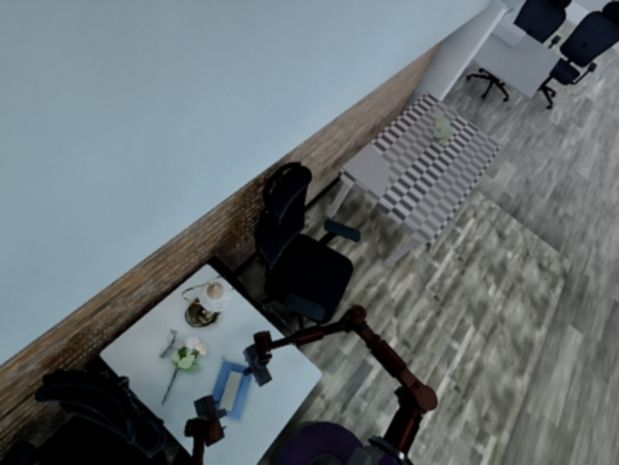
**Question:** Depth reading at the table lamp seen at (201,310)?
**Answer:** In this image, the depth of the table lamp seen at (201,310) is roughly 158cm.

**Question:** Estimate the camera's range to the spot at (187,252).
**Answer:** Looking through the camera, the spot at (187,252) is about 154cm away.

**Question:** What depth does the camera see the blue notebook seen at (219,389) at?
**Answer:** The range from the camera to the blue notebook seen at (219,389) is 146cm.

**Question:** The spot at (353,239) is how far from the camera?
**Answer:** The range from the camera to the spot at (353,239) is 212cm.

